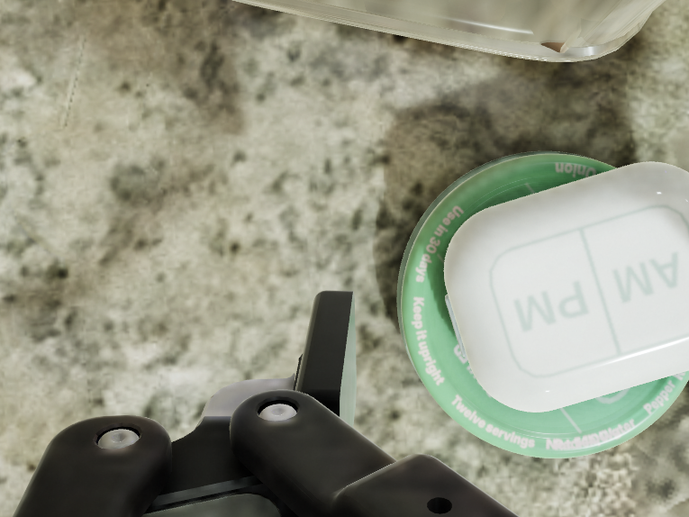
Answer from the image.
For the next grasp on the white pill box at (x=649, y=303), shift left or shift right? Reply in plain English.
Relative to the gripper, the white pill box at (x=649, y=303) is on the right.

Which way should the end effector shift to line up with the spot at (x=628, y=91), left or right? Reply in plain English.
In the photo, the spot at (x=628, y=91) is found to the right of the gripper.

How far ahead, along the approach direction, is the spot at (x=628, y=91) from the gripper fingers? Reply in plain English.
The forward offset of the spot at (x=628, y=91) from the gripper's fingertips along the gripper's axis is 6.5 centimeters.

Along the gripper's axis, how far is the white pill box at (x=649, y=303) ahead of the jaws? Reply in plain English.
The axial distance from the jaws to the white pill box at (x=649, y=303) is 1.2 centimeters.

